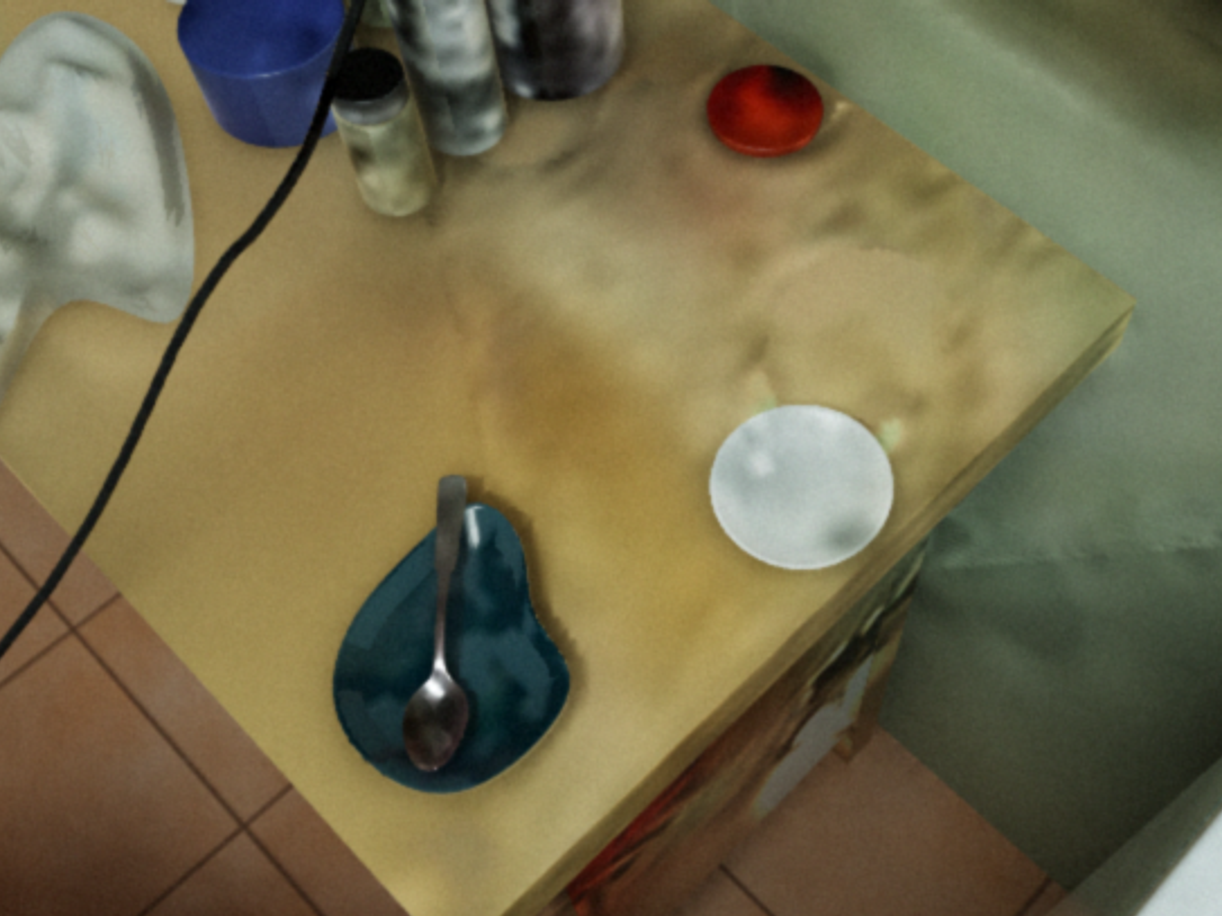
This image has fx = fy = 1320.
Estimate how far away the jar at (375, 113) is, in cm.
74.8
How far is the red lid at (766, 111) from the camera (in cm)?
83.1
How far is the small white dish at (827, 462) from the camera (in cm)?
69.3
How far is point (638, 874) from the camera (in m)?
1.114
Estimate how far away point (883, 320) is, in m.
0.763
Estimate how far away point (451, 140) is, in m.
0.806
